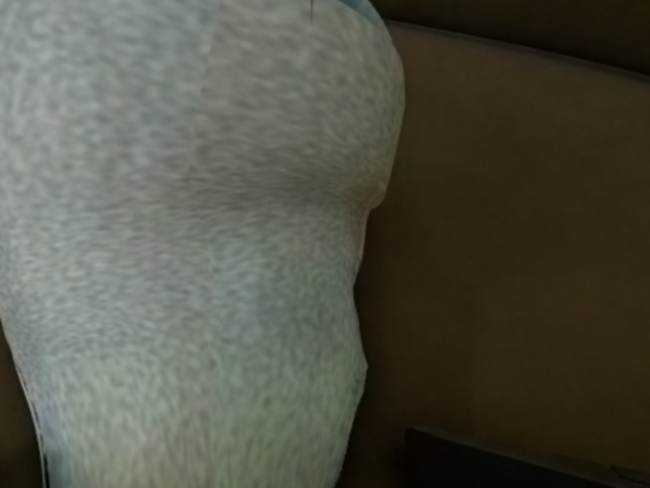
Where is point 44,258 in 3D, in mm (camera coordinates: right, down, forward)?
(-53, 3, 78)

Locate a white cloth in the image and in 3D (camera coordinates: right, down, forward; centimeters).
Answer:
(203, 314), at (-2.4, 1.3, 8.4)

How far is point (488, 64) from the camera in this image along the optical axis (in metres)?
0.26

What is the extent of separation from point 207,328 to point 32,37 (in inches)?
2.43

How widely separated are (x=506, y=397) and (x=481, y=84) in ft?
0.52

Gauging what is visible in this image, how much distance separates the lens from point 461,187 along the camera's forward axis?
179 mm

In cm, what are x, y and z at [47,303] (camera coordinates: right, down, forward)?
(-5.2, 1.1, 7.8)

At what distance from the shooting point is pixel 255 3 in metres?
0.08

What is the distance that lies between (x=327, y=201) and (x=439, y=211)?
2.81 inches

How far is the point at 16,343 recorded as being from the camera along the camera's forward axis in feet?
0.26

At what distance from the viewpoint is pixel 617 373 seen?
0.14 meters

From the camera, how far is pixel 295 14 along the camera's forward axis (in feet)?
0.28

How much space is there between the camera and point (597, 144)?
0.22m

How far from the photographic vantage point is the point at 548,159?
20.4 cm

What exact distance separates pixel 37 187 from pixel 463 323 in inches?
4.34
